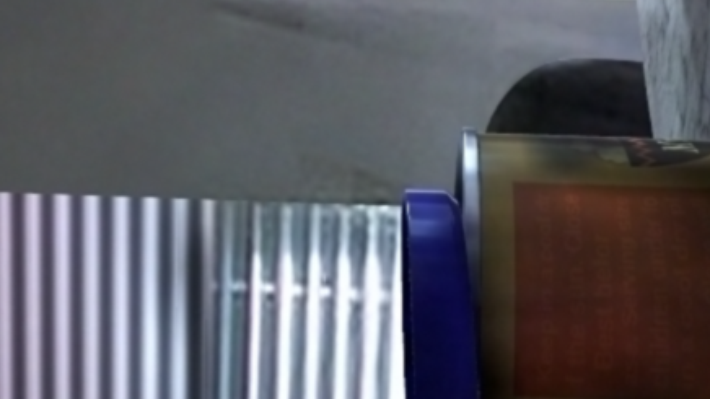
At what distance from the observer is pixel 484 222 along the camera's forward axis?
0.567ft

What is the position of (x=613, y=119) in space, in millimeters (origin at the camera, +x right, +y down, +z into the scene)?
(369, -114, 1517)

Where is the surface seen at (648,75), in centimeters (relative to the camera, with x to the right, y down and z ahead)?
(18.1, -7.6, 65.0)

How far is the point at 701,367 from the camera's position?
0.163 m

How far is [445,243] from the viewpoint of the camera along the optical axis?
6.50 inches

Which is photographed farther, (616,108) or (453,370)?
(616,108)

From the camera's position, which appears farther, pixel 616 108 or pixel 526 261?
pixel 616 108

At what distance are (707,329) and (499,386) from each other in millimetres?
33

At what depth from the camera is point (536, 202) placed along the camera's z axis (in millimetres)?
175

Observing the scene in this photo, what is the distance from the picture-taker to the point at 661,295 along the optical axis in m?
0.165

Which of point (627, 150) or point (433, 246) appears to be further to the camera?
point (627, 150)

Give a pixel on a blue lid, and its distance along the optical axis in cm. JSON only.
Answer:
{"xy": [429, 263], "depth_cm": 16.2}

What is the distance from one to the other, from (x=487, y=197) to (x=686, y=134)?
403 mm

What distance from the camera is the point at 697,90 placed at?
0.528 meters

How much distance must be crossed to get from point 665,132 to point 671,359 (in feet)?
1.506

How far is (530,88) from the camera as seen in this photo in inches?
60.74

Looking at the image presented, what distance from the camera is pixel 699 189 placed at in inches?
6.95

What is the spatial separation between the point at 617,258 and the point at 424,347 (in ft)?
0.122
